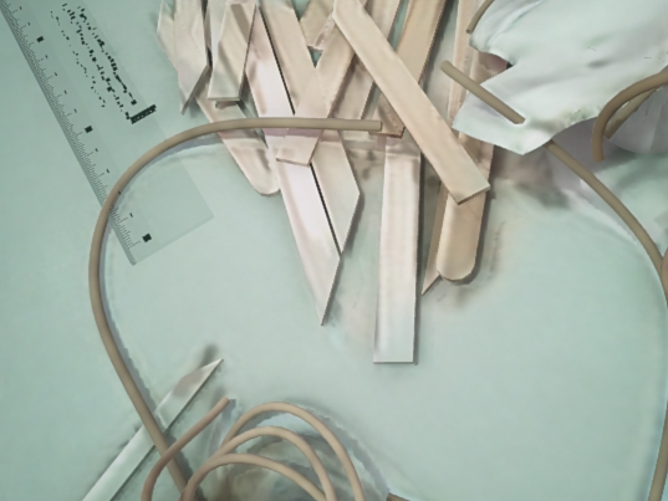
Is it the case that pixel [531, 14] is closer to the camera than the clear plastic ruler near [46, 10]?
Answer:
yes
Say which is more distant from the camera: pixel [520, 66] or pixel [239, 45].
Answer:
pixel [239, 45]
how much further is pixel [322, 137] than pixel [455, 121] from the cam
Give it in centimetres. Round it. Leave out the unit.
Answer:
4
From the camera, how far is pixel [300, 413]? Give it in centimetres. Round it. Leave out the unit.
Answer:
20
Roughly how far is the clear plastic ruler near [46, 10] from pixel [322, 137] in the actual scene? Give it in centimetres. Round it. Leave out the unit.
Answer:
13
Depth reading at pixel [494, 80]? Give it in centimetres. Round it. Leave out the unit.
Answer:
21
